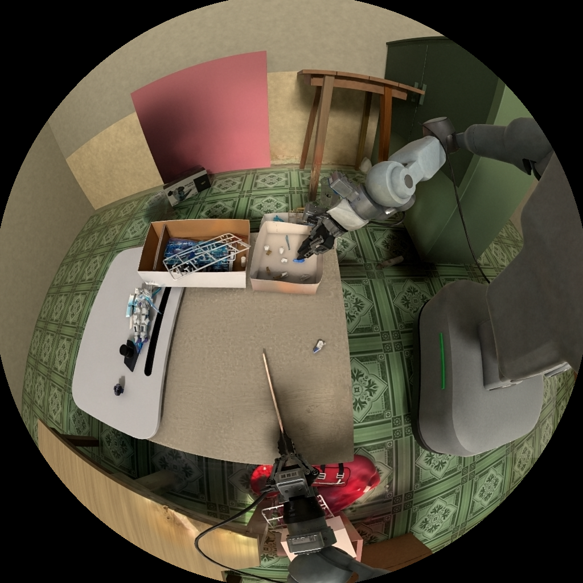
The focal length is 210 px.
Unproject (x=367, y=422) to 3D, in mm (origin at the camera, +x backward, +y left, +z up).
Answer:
(-546, -249, -430)

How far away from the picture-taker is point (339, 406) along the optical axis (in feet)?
1.240

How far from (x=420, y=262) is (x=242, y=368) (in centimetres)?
92.5

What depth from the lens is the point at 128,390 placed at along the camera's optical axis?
0.356m

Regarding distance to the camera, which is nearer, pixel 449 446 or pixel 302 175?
pixel 449 446

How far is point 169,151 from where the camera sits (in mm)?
1160

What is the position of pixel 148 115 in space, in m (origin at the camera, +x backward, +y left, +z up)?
(-0.847, 1.052, 1.295)

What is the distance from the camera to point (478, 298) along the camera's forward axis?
0.464m

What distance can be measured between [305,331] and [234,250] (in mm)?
301

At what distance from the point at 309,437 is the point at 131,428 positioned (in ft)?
1.382

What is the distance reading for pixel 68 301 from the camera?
2.721ft

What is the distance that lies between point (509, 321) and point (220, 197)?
1453 millimetres

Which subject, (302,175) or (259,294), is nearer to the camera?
(259,294)

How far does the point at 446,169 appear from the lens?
0.564 m

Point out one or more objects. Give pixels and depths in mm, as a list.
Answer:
- white model kit runner (246, 246): 510 mm
- white cardboard parts tray (260, 263): 572 mm

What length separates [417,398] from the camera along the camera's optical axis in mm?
490

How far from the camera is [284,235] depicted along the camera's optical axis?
62.6 centimetres

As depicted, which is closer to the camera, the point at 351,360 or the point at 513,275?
the point at 513,275
